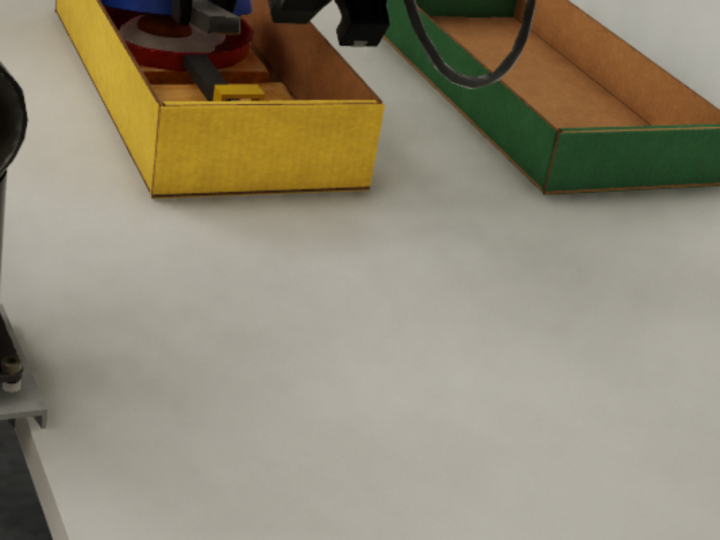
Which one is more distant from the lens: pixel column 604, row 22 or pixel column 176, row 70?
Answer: Pixel column 604, row 22.
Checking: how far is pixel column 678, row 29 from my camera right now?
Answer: 1096 mm.
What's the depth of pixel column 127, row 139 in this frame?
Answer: 828 mm.
